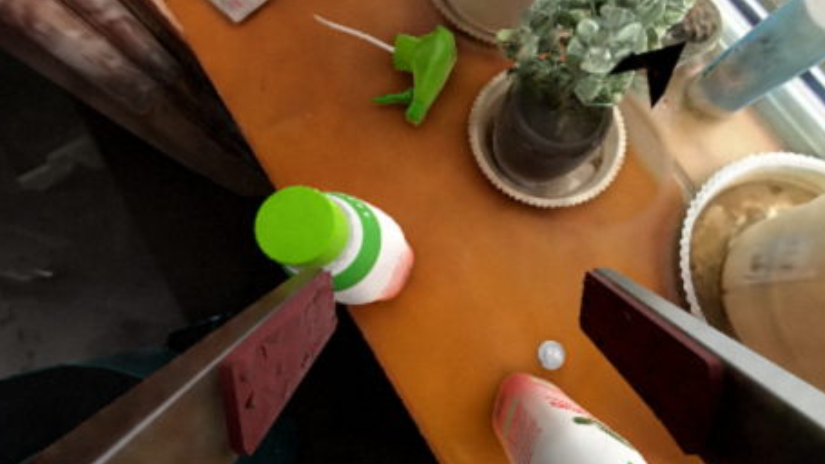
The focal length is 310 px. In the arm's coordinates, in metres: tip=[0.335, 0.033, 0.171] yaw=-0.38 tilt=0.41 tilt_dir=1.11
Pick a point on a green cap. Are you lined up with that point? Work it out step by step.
Green cap: at (321, 231)
Where the gripper would land: (440, 293)
Gap right in the picture ≈ -0.048 m
Gap up in the picture ≈ 0.024 m
Picture right, in the arm's axes = (cos(yaw), sin(yaw)) = (cos(-0.38), sin(-0.38)) = (0.929, -0.371)
Picture up, in the arm's axes = (-sin(yaw), cos(yaw)) = (0.371, 0.929)
Move = gap right × picture right + gap up × picture up = -0.048 × (0.929, -0.371) + 0.024 × (0.371, 0.929) = (-0.036, 0.040) m
Target = tip + move = (0.335, 0.033) + (-0.036, 0.040) = (0.299, 0.073) m
Distance to move = √((-0.036)² + 0.040²) = 0.054 m
Lined up (within 0.02 m)? 0.054 ≥ 0.02, so no
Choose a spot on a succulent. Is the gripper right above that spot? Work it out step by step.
Succulent: at (577, 100)
Where the gripper would land: (440, 293)
Gap right in the picture ≈ 0.125 m
Gap up in the picture ≈ 0.177 m
Picture right, in the arm's axes = (cos(yaw), sin(yaw)) = (cos(-0.38), sin(-0.38)) = (0.929, -0.371)
Picture up, in the arm's axes = (-sin(yaw), cos(yaw)) = (0.371, 0.929)
Move = gap right × picture right + gap up × picture up = 0.125 × (0.929, -0.371) + 0.177 × (0.371, 0.929) = (0.182, 0.118) m
Target = tip + move = (0.335, 0.033) + (0.182, 0.118) = (0.517, 0.151) m
Distance to move = √(0.182² + 0.118²) = 0.217 m
Lined up (within 0.02 m)? 0.217 ≥ 0.02, so no
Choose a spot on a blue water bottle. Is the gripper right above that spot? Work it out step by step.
Blue water bottle: at (727, 78)
Where the gripper would land: (440, 293)
Gap right in the picture ≈ 0.276 m
Gap up in the picture ≈ 0.206 m
Picture right, in the arm's axes = (cos(yaw), sin(yaw)) = (cos(-0.38), sin(-0.38)) = (0.929, -0.371)
Picture up, in the arm's axes = (-sin(yaw), cos(yaw)) = (0.371, 0.929)
Move = gap right × picture right + gap up × picture up = 0.276 × (0.929, -0.371) + 0.206 × (0.371, 0.929) = (0.333, 0.089) m
Target = tip + move = (0.335, 0.033) + (0.333, 0.089) = (0.668, 0.122) m
Distance to move = √(0.333² + 0.089²) = 0.345 m
Lined up (within 0.02 m)? 0.345 ≥ 0.02, so no
